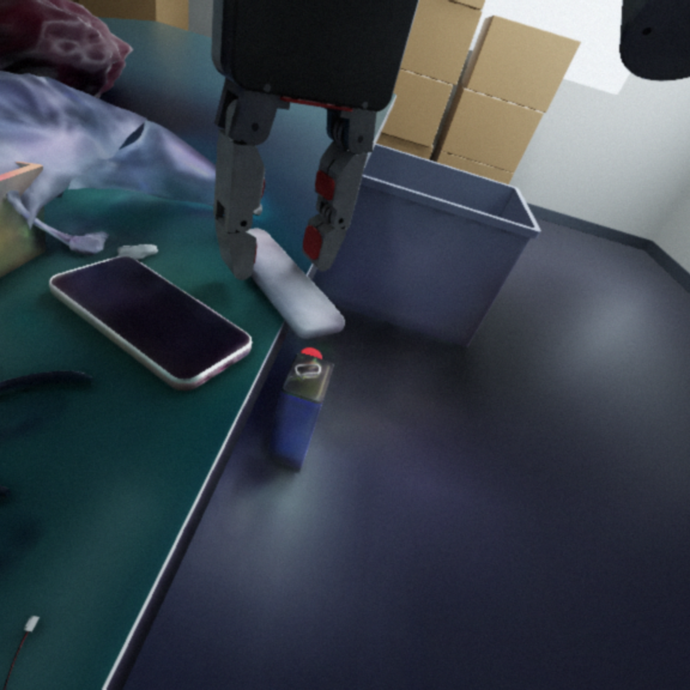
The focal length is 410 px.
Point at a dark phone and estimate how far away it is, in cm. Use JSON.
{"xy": [147, 328], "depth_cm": 31.4}
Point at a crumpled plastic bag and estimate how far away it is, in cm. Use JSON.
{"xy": [61, 141], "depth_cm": 37.5}
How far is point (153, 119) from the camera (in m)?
0.76
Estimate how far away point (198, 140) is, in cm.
72.6
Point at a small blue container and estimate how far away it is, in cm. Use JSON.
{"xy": [291, 428], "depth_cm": 105.4}
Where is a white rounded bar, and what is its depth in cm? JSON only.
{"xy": [308, 302], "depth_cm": 39.4}
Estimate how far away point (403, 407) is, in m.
1.45
